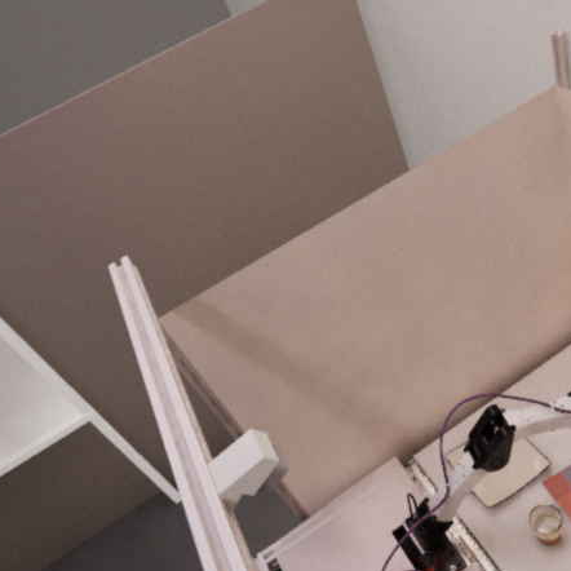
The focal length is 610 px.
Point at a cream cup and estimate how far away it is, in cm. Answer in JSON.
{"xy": [550, 529], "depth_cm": 153.5}
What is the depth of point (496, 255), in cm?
161.2
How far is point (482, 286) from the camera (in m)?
1.645
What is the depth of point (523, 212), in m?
1.582
